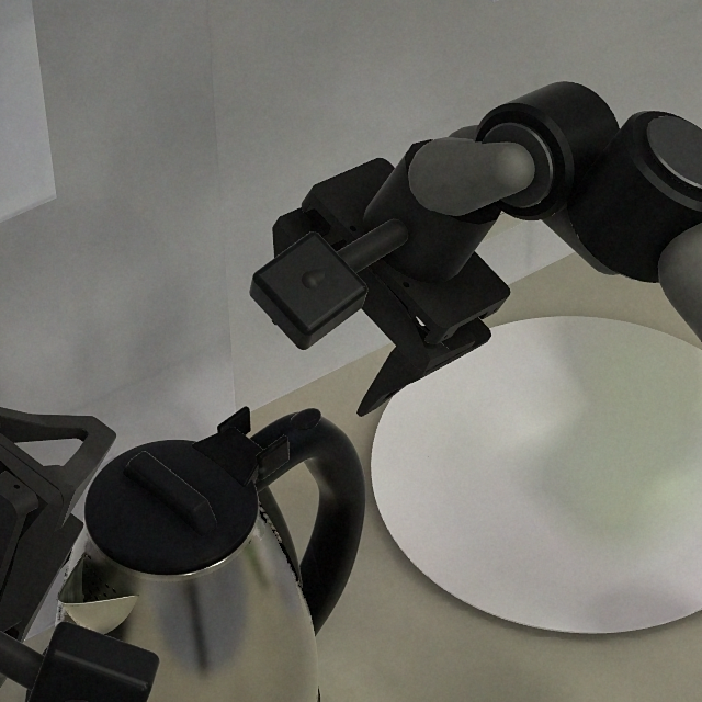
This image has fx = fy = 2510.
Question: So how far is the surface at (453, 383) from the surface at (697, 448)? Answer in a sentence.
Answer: The surface at (453, 383) and the surface at (697, 448) sit about 0.17 meters from each other.

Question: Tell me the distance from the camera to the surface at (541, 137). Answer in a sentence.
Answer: As far as I can tell, the surface at (541, 137) is 1.18 meters from the camera.

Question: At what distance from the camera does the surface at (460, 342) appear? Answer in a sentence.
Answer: As far as I can tell, the surface at (460, 342) is 1.28 meters from the camera.

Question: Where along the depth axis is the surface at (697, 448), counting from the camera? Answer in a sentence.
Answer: The surface at (697, 448) has a depth from the camera of 1.68 meters.

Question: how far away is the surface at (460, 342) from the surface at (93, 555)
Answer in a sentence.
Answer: The Euclidean distance from the surface at (93, 555) to the surface at (460, 342) measures 0.24 meters.

